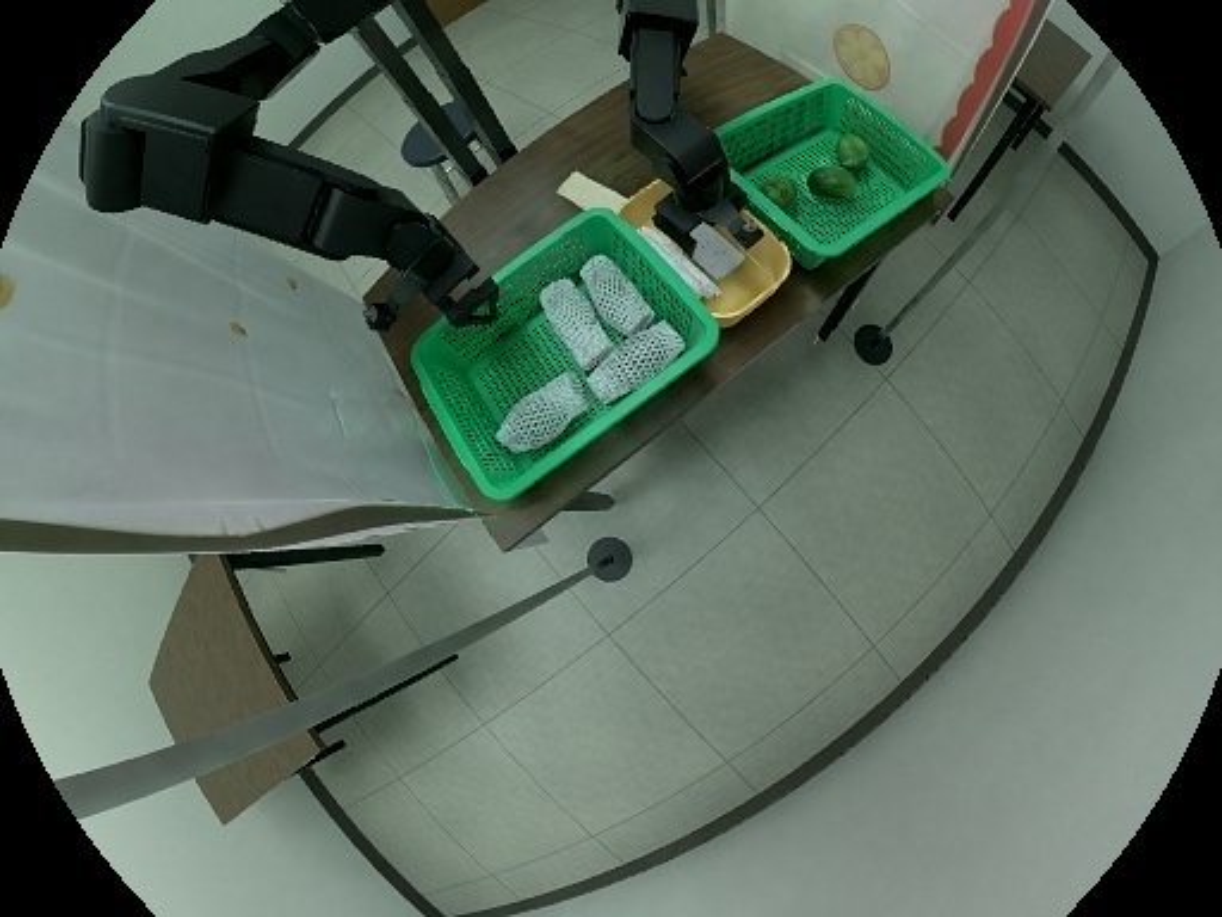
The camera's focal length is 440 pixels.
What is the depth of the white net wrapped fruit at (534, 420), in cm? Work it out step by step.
True size ≈ 13.2 cm
Edges: (501, 441), (584, 389)
Apparent size = sqrt((584 - 501)^2 + (441 - 389)^2) = 98 px
Depth = focal length * true size / apparent size = 440 * 13.2 / 98 = 59.3 cm
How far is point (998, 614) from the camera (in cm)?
93.5
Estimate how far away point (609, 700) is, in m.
1.280
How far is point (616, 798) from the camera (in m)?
1.230
